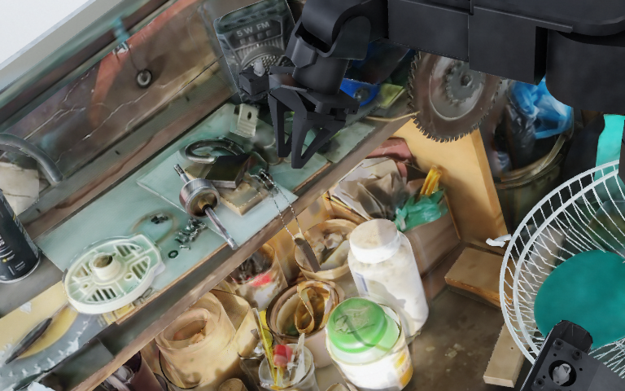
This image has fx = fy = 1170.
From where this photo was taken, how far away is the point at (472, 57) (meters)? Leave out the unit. 1.27
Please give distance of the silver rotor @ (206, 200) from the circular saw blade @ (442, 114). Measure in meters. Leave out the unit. 0.34
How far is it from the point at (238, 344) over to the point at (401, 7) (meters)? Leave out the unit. 0.57
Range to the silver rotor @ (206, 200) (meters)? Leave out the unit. 1.39
